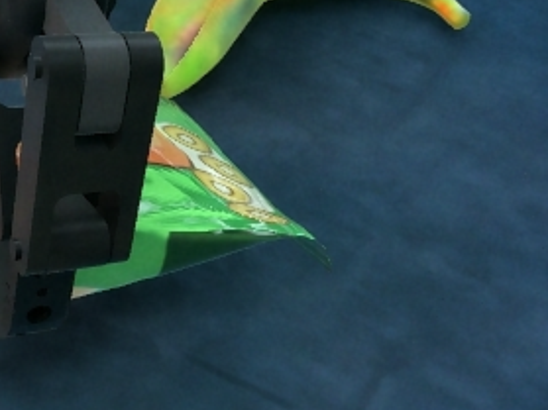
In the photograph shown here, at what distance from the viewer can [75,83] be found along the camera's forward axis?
8.91 inches

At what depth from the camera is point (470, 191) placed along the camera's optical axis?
1.507 feet

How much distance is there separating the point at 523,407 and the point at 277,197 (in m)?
0.119

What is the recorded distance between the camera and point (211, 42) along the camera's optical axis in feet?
1.491

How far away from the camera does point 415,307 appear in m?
0.401

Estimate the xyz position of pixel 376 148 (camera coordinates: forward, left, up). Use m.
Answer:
(0.467, -0.041, 0.023)

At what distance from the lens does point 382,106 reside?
491 mm

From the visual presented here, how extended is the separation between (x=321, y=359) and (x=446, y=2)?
0.240 meters

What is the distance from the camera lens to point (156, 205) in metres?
0.320

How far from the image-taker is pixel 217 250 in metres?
0.329

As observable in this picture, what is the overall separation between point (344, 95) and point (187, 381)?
0.180 m

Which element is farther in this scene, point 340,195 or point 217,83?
point 217,83

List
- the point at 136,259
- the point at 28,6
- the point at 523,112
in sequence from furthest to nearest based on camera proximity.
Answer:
the point at 523,112 → the point at 136,259 → the point at 28,6

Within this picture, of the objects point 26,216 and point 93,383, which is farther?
point 93,383

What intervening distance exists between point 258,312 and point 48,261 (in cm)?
13.7

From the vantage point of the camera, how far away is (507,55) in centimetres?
54.7

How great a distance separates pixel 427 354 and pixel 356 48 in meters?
0.184

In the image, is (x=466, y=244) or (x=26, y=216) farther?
(x=466, y=244)

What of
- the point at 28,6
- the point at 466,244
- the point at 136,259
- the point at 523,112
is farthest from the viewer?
the point at 523,112

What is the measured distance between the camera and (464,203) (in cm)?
45.3

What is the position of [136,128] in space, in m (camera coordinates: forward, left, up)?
(0.240, 0.029, 0.016)

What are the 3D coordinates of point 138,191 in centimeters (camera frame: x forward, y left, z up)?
(25.2, 2.9, 0.3)

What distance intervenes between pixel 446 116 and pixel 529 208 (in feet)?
0.200
